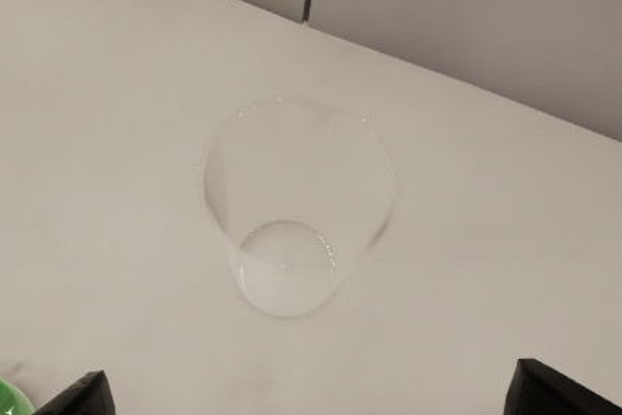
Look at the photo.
1. Looking at the image, does point (203, 82) sit to the right of the end effector? Yes or no?
No
2. gripper cam: up or down to line up with point (203, 82)? Tell me briefly.
That's a move up.
3. How far into the scene is the transparent cup at (288, 232), counting from the camera? Tell me briefly.
It's roughly 273 millimeters from the lens.
